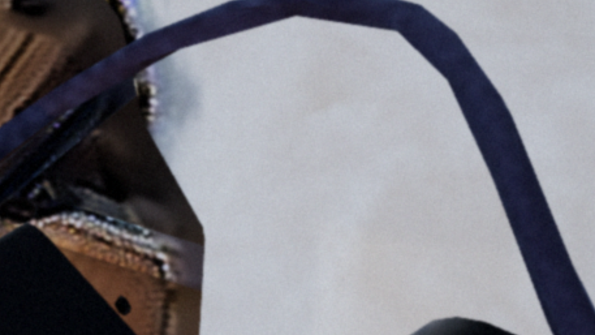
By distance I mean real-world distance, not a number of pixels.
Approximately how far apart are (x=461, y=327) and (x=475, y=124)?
46mm

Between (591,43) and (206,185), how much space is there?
0.418 feet

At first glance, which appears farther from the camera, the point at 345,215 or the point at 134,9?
the point at 134,9

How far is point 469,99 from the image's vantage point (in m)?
0.33

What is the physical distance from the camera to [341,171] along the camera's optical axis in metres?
0.57

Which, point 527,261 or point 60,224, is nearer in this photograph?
point 527,261

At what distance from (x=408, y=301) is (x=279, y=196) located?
47 millimetres

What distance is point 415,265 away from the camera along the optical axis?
0.57m

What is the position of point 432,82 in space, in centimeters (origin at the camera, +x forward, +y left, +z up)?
(61.1, -3.9, 2.4)

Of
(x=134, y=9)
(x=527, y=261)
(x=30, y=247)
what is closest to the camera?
(x=527, y=261)

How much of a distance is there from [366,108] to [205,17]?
0.663 ft

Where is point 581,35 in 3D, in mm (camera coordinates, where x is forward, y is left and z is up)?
(633, -84, 39)

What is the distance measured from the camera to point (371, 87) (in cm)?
60.6

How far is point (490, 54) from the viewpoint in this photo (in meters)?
0.62

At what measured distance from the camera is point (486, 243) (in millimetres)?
591

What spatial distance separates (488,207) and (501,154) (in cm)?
28.5

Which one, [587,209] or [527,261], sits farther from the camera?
[587,209]

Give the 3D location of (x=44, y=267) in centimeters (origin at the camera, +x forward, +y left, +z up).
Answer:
(34.4, 4.1, -1.6)

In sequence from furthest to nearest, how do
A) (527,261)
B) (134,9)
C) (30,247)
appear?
(134,9)
(30,247)
(527,261)

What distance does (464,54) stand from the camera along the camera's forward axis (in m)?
0.34

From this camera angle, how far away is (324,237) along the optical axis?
0.57 m

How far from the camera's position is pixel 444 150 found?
59.1 centimetres
